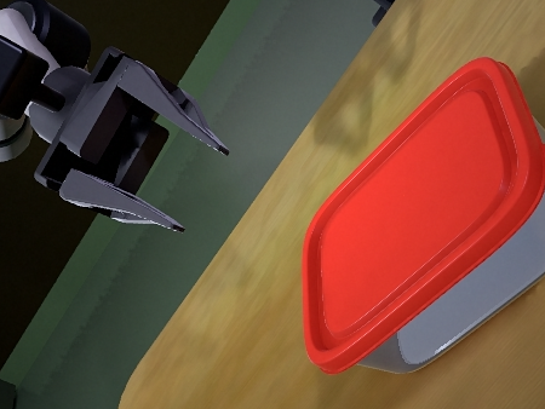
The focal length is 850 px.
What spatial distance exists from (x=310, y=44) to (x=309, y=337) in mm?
1843

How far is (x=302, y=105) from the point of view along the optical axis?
2.04 metres

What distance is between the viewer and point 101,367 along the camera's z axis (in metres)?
2.39

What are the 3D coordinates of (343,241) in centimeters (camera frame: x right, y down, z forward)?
(3.7, 1.9, 44.4)

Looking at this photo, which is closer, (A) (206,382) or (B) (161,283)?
(A) (206,382)

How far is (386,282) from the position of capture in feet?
1.28

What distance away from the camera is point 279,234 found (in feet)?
2.12

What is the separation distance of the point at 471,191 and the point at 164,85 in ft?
0.87

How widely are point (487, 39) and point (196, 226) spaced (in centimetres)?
178.5

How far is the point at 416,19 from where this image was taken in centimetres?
62.2

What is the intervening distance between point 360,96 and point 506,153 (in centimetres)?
28.4

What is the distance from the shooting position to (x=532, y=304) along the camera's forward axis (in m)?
0.38

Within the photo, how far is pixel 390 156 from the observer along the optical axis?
1.490 ft

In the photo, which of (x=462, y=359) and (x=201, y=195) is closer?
(x=462, y=359)

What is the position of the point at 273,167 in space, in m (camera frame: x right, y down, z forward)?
(0.001, -0.087, 2.007)

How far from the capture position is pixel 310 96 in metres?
2.02
